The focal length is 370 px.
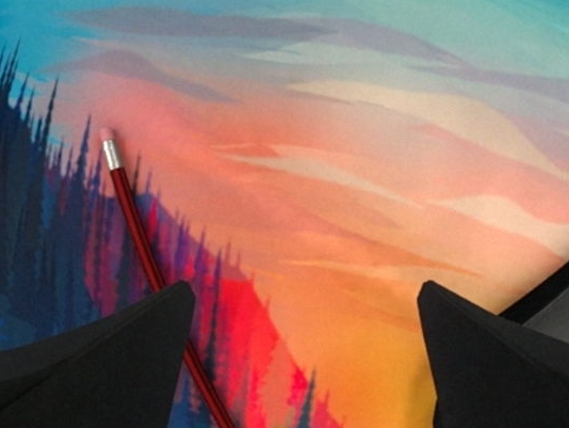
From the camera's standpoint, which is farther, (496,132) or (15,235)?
(15,235)

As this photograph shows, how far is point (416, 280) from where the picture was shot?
163mm

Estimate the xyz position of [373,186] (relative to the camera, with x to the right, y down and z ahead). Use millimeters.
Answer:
(41, -12, 168)

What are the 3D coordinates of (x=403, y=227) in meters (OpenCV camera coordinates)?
(0.055, 0.007, 0.168)

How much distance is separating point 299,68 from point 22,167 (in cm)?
16.7

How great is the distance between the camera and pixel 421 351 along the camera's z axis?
6.70 inches

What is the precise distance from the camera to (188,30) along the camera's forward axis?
17.0 centimetres

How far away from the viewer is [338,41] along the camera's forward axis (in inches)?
6.49

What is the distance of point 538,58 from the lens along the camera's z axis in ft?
0.52

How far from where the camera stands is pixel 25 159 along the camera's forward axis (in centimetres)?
18.0

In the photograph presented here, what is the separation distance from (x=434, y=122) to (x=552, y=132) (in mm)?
71

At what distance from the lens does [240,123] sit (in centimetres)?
17.0

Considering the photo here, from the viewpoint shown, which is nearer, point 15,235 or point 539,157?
point 539,157

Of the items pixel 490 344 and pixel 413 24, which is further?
pixel 413 24

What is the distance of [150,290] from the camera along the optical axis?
178 mm

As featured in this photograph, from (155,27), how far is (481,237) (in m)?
0.20

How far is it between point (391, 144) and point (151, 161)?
115 mm

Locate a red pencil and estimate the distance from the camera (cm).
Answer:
(147, 260), 17.1 cm
